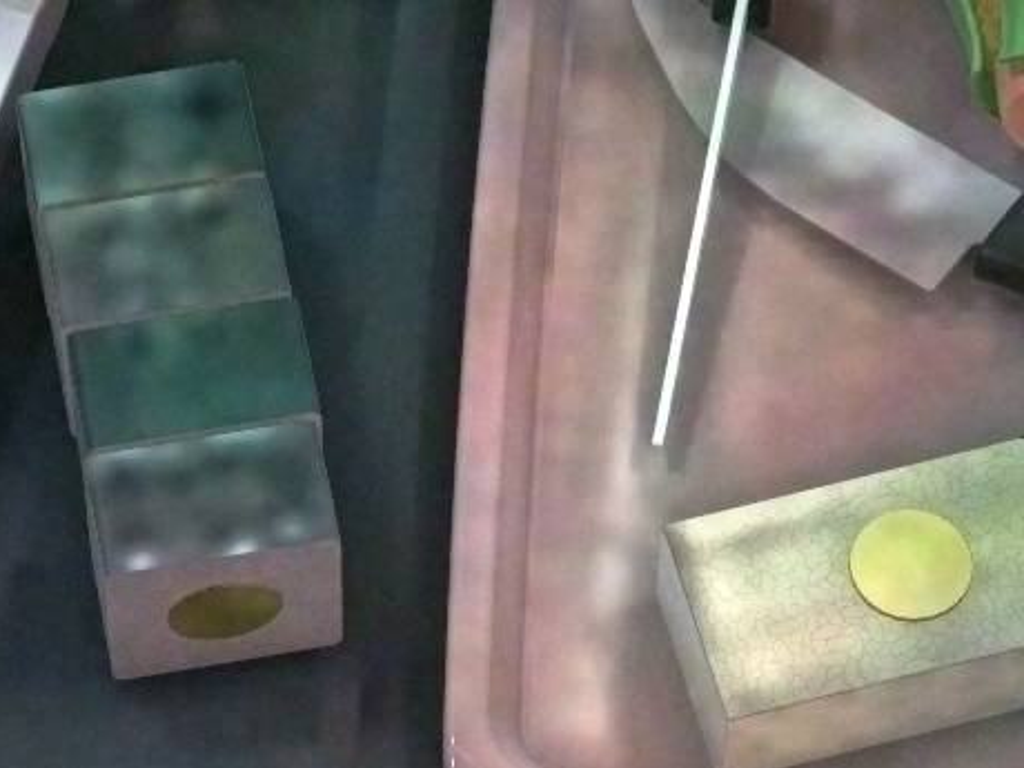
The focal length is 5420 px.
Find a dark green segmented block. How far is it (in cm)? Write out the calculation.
Pixel: (163, 259)
Opposite edges: (51, 324), (289, 281)
Size in the image = √((289 − 51)² + (324 − 281)²) = 242 px
Real size ≈ 3.8 cm
Depth = focal length × real size ÷ size in the image = 5420 × 3.8 ÷ 242 = 85.1 cm
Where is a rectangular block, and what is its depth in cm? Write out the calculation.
Pixel: (893, 559)
Opposite edges: (832, 485), (894, 740)
Size in the image = √((894 − 832)² + (740 − 485)²) = 262 px
Real size ≈ 4.1 cm
Depth = focal length × real size ÷ size in the image = 5420 × 4.1 ÷ 262 = 84.8 cm
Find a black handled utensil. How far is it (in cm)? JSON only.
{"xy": [742, 18], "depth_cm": 88.0}
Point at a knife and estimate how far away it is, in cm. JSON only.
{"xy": [833, 159], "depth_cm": 88.3}
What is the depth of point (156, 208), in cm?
85.1
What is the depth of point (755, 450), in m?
0.868
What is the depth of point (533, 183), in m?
0.883
